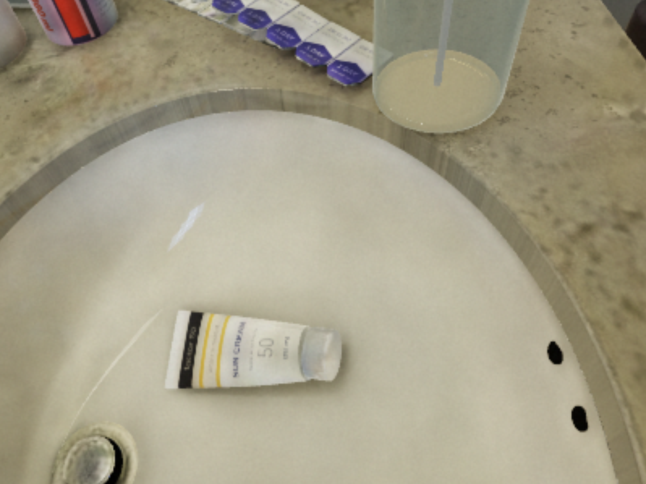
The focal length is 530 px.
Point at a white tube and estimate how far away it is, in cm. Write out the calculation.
Pixel: (276, 360)
Endpoints: (238, 316), (238, 386)
Span in pixels = 386 - 316 = 70 px
Real span ≈ 5.0 cm
Distance = focal length × real span / span in pixels = 530 × 5.0 / 70 = 37.9 cm
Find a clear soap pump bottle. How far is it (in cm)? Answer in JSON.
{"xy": [446, 76], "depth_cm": 27.8}
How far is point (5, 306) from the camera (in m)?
0.36
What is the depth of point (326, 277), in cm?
40.4
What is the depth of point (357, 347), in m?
0.38
